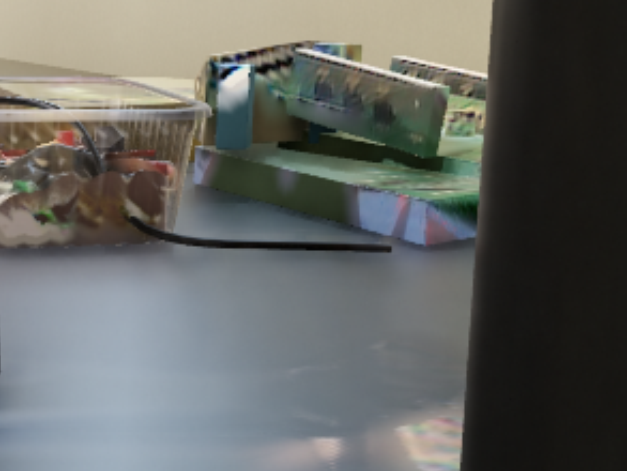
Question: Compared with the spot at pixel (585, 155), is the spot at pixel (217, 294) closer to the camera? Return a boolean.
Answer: false

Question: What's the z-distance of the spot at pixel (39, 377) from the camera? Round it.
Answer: 28 cm

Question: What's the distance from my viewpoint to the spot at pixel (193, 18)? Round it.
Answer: 121 cm

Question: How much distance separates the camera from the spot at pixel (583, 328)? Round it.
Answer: 15 cm

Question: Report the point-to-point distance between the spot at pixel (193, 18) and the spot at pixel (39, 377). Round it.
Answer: 96 cm

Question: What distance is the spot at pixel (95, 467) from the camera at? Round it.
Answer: 23 cm

